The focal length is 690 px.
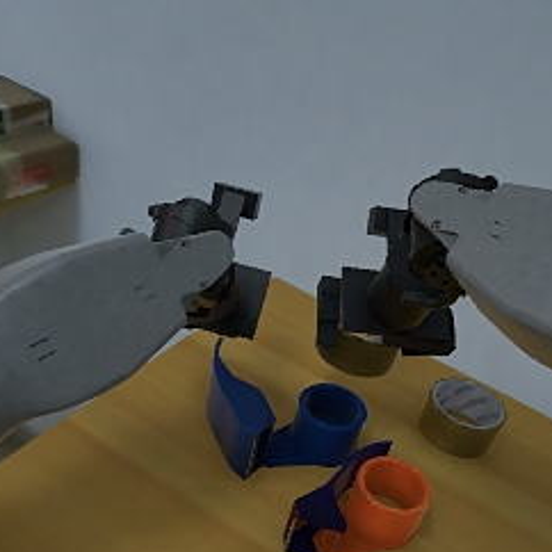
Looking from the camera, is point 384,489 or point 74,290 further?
point 384,489

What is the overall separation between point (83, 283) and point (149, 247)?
0.051m

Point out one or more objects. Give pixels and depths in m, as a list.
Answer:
- blue tape dispenser (247, 420): 0.647 m

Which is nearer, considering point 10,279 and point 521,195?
point 10,279

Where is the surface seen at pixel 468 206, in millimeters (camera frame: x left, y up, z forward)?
(-132, 46, 490)

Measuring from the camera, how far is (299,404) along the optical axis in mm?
700

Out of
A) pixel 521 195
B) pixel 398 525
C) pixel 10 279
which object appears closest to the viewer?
pixel 10 279

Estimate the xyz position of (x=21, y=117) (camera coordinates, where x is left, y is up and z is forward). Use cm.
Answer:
(37.9, 23.0, 108.6)

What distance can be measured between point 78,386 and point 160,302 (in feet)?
0.255

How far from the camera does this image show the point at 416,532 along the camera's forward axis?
64.2cm

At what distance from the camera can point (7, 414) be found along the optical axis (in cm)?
40.8

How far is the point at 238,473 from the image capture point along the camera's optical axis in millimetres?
667

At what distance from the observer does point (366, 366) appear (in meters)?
0.711

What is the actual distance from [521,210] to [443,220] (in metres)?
0.053

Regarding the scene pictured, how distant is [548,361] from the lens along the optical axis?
1.552 feet

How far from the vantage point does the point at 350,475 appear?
670 mm

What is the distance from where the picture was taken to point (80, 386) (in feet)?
1.410

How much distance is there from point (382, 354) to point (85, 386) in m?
0.359
